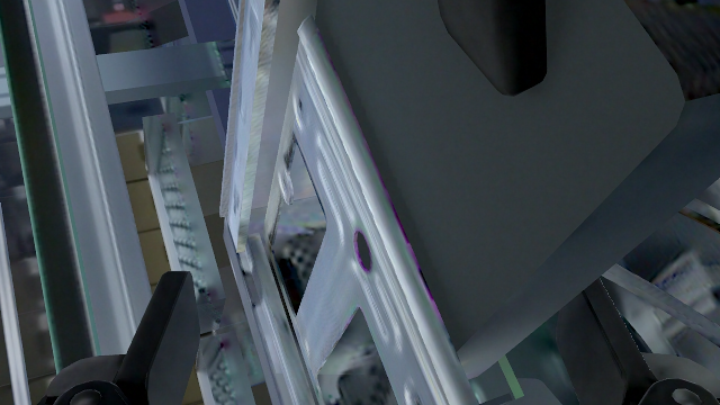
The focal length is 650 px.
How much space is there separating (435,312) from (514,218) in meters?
0.041

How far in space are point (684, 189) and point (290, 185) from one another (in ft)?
0.503

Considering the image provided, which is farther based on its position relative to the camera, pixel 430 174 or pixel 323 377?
pixel 323 377

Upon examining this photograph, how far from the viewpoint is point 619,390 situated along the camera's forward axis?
0.118m

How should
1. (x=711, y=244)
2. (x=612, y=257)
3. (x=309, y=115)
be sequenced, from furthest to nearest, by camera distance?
(x=711, y=244)
(x=309, y=115)
(x=612, y=257)

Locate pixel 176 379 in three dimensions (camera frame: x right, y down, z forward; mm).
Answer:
(-38, 37, 135)

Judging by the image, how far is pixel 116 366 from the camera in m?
0.123

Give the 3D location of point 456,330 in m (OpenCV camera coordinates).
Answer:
(0.021, 0.028, 0.144)

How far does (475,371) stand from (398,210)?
5.9 centimetres

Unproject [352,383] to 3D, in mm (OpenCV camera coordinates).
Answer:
(-3, 75, 269)

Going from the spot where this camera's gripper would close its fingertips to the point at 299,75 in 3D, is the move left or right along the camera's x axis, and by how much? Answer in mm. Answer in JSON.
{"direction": "left", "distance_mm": 22}

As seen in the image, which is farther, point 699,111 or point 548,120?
point 548,120

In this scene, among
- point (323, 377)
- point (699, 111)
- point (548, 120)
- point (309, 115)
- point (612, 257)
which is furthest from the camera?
point (323, 377)

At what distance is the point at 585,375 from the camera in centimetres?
13.6

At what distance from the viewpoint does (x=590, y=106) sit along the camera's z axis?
0.275 ft

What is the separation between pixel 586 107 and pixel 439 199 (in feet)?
0.177

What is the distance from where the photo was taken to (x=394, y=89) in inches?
5.66

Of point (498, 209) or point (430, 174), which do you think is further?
point (430, 174)

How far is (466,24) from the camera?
93 mm

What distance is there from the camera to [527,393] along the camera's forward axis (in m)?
0.283

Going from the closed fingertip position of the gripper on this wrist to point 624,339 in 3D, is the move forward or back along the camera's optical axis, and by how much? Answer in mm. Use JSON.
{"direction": "back", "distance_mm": 40}

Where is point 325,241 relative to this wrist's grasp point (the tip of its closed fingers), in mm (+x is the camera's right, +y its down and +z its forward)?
(-15, -5, 39)

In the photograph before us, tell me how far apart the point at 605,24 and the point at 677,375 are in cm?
7.5

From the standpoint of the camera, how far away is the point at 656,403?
0.349 feet

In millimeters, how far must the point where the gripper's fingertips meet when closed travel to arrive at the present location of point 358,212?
17

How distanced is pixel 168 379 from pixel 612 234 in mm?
88

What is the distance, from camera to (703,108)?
0.233 feet
